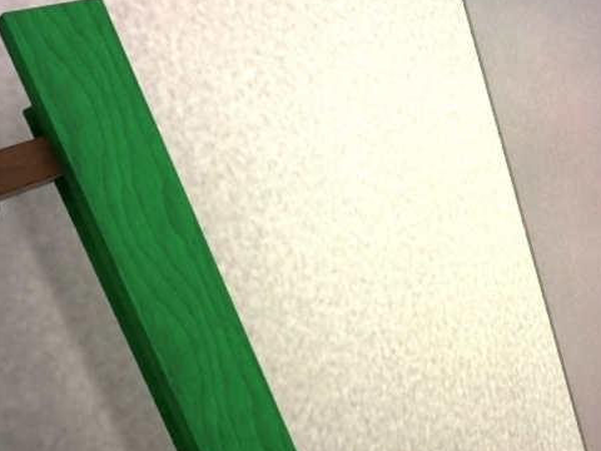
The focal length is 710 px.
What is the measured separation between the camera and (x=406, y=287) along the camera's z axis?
13.18 inches

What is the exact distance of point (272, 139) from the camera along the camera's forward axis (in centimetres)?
29.5

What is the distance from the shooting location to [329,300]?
0.30m

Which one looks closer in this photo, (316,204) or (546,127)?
(316,204)

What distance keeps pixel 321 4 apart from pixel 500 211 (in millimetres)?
156

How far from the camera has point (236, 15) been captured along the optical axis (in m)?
0.29

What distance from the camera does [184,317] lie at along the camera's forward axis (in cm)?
18.3

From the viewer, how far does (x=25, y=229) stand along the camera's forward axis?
0.22 m

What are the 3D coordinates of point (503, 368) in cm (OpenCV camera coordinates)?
(10.8, 7.6, 37.6)

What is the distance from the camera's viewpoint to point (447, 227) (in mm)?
365

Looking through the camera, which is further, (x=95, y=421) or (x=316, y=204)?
(x=316, y=204)

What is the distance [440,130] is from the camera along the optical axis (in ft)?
1.23

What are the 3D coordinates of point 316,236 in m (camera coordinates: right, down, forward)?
(0.007, 0.005, 0.302)

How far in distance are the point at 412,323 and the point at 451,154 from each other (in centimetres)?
9.9

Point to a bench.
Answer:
[148, 211]

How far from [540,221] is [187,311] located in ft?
0.92

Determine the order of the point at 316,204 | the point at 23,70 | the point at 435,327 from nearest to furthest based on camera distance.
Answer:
the point at 23,70, the point at 316,204, the point at 435,327

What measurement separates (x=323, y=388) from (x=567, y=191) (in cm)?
19.2
